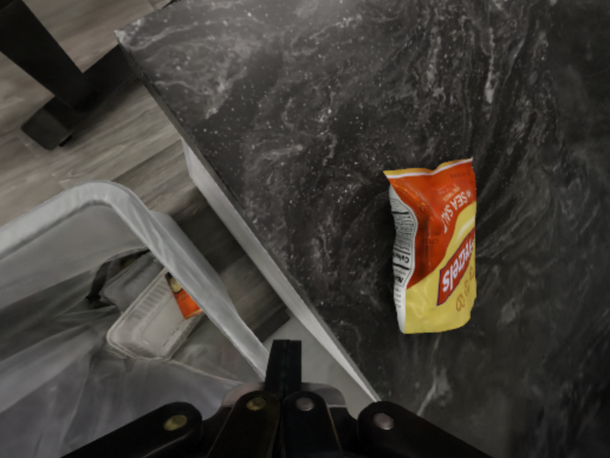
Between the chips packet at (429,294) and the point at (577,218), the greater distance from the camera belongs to the point at (577,218).
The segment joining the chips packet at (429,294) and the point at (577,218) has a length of 26.0 cm.
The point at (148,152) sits 91.7 cm from the camera.
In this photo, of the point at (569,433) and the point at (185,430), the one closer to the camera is the point at (185,430).
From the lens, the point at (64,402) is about 43.6 cm away.
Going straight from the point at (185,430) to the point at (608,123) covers 50.5 cm.
